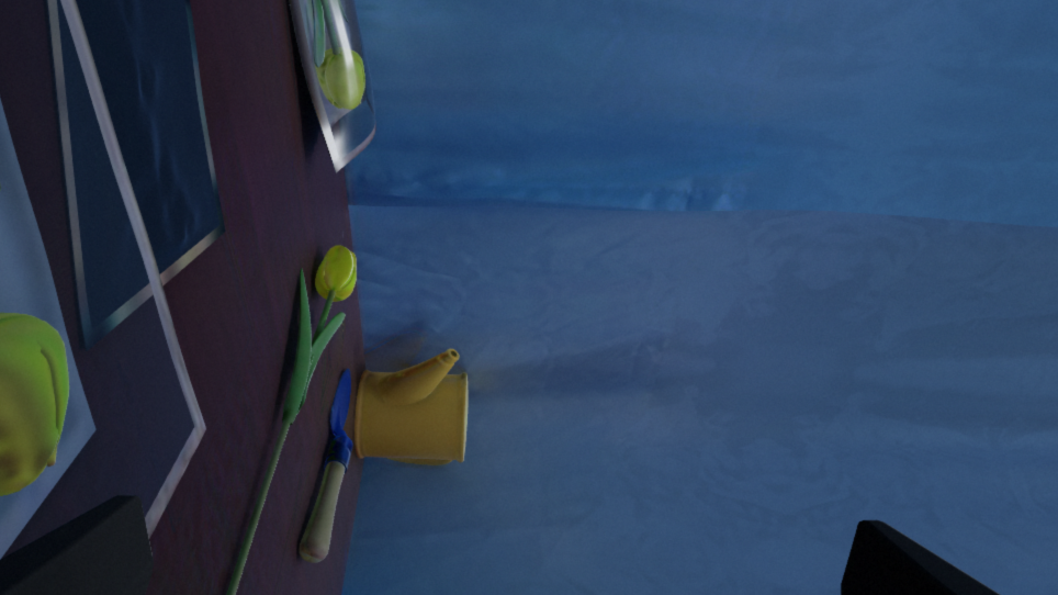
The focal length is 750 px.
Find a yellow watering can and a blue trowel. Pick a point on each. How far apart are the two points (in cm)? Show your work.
Yellow watering can: at (409, 402), depth ≈ 80.6 cm
Blue trowel: at (319, 539), depth ≈ 56.4 cm
Difference across the image ≈ 6.2 cm
Depth difference = 80.6 − 56.4 = 24.2 cm
Straight-line distance = √(difference across the image² + depth difference²) = √(6.2² + 24.2²) = 25.0 cm
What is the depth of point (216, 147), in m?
0.36
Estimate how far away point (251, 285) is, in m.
0.43
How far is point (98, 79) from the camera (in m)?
0.19
